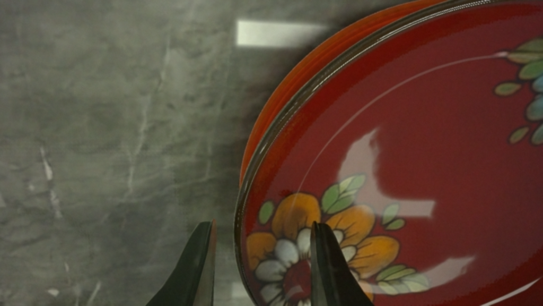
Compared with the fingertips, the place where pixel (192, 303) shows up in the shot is lower.
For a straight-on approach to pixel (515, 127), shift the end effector 9.0 cm to the right and 4.1 cm up.
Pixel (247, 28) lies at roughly 15.7 cm from the camera.
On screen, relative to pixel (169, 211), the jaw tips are lower.
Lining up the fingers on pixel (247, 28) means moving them 0.6 cm to the left and 7.0 cm up.
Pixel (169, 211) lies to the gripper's left.
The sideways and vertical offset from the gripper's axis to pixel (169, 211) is 4.4 cm to the left and 1.2 cm down.
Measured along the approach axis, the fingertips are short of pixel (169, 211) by 4.2 cm.
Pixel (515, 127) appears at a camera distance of 14.7 cm.
